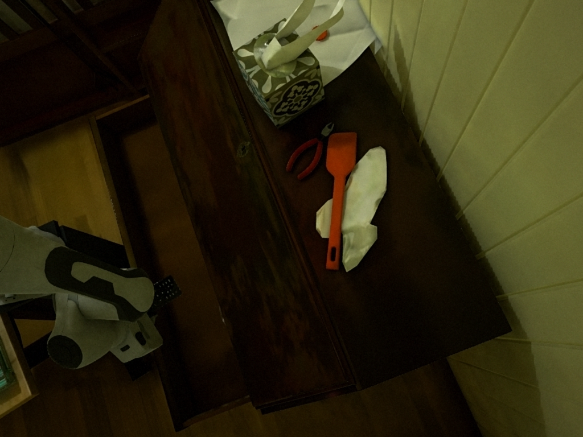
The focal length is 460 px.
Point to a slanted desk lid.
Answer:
(210, 161)

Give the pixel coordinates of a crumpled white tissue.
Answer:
(361,210)

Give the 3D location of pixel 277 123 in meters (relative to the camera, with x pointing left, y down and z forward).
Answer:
(0.027, -0.182, 0.873)

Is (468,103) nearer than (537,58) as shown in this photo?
No

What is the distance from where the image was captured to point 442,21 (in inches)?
23.63

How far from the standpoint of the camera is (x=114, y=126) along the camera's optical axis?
4.896ft

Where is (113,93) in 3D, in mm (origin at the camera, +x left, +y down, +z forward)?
(830, -584, 2129)

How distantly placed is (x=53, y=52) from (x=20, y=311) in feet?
3.536

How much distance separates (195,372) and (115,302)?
2.006ft

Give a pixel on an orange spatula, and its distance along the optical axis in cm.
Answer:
(339,145), 85.9 cm

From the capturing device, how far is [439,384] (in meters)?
1.722

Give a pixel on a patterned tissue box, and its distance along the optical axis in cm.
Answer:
(277, 93), 77.8 cm

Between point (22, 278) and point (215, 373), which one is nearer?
point (22, 278)

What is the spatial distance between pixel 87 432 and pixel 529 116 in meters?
2.012

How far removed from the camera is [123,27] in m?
1.823

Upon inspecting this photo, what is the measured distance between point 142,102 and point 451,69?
1067mm

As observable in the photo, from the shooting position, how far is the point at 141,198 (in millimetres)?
1467

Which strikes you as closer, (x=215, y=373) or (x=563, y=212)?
(x=563, y=212)

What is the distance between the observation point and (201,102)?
103.1cm

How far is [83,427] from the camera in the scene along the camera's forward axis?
187.4cm

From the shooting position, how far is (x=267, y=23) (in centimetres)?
95.3
